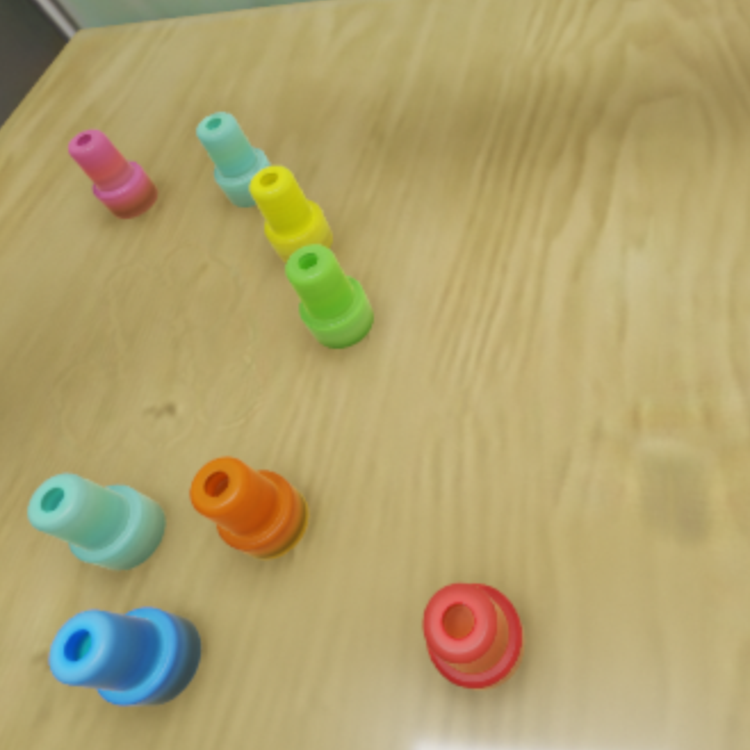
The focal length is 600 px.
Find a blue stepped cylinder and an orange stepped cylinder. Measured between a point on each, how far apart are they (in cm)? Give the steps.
Blue stepped cylinder: at (124, 662), depth ≈ 15.9 cm
Orange stepped cylinder: at (238, 493), depth ≈ 17.0 cm
Offset in the image plane ≈ 5.1 cm
Depth offset = 17.0 - 15.9 = 1.1 cm
Distance = √(offset in the image plane² + depth offset²) = √(5.1² + 1.1²) = 5.2 cm
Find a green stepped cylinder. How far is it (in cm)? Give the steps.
Pixel: (338, 297)
Opposite edges: (303, 246), (353, 345)
Size in pixels = √((353 - 303)² + (345 - 246)²) = 111 px
Physical size ≈ 4.2 cm
Depth = focal length × physical size / size in pixels = 600 × 4.2 / 111 = 22.7 cm
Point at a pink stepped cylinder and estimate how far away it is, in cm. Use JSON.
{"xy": [131, 194], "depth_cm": 29.2}
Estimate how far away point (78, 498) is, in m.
0.179
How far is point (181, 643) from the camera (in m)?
0.177
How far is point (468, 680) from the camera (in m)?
0.155
